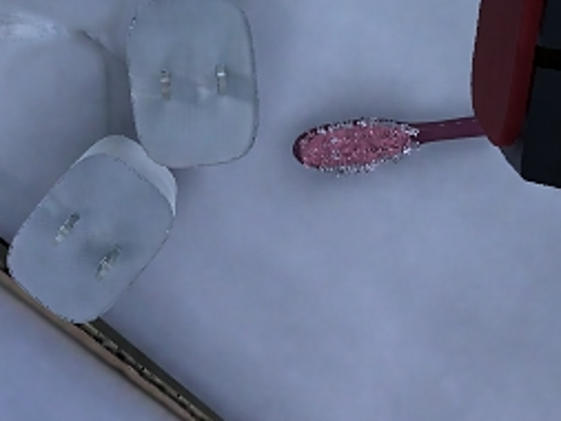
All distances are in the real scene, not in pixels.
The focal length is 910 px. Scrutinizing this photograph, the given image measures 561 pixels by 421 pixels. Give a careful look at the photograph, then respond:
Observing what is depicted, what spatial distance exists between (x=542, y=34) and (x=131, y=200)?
4.53 inches

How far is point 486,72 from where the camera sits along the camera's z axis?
0.504 feet

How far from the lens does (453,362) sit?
0.28 m

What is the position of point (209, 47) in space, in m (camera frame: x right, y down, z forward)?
(-0.017, -0.038, 0.214)

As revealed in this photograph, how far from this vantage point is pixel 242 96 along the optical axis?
21.7 centimetres

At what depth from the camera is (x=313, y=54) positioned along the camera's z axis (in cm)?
26.3

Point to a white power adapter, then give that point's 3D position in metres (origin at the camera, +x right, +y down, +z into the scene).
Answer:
(189, 67), at (-0.022, -0.034, 0.214)

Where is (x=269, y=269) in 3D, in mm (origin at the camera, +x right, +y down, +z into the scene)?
(-4, 17, 273)

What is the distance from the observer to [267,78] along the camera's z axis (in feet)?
0.86

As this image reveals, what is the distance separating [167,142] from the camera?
8.53 inches

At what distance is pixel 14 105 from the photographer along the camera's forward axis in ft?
0.84

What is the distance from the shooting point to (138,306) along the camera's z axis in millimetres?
271
